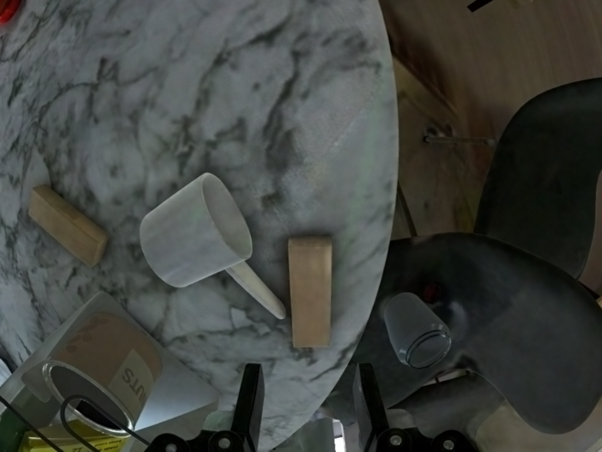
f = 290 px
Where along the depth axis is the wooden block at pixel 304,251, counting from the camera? 16.1 centimetres
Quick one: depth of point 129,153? 15.6 centimetres
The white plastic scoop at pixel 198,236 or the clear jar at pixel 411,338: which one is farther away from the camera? the clear jar
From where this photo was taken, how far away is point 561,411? 25.0 centimetres
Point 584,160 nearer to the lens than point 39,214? no
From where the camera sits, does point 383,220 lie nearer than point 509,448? yes
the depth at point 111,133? 15.1 centimetres
